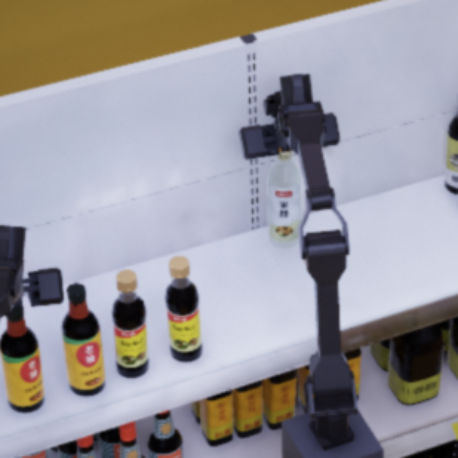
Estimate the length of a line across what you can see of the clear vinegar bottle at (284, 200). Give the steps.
True size ≈ 6.7 cm
Endpoints: (268, 200), (302, 200)
Size in pixels = 302 − 268 = 34 px
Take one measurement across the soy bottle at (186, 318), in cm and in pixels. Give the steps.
True size ≈ 6.0 cm
Endpoints: (167, 320), (199, 317)
Size in pixels = √((199 − 167)² + (320 − 317)²) = 32 px
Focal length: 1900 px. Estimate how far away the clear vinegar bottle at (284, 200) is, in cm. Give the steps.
Distance from the camera = focal length × true size ÷ size in pixels = 1900 × 6.7 ÷ 34 = 374.4 cm
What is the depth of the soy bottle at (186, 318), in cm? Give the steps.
Distance from the camera = focal length × true size ÷ size in pixels = 1900 × 6.0 ÷ 32 = 356.2 cm
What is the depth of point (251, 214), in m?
3.871
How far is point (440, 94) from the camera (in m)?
3.902
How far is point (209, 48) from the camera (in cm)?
359.4
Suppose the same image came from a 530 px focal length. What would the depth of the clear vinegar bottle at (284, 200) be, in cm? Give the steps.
Distance from the camera = focal length × true size ÷ size in pixels = 530 × 6.7 ÷ 34 = 104.4 cm
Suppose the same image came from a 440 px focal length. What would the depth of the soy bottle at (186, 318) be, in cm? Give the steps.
Distance from the camera = focal length × true size ÷ size in pixels = 440 × 6.0 ÷ 32 = 82.5 cm
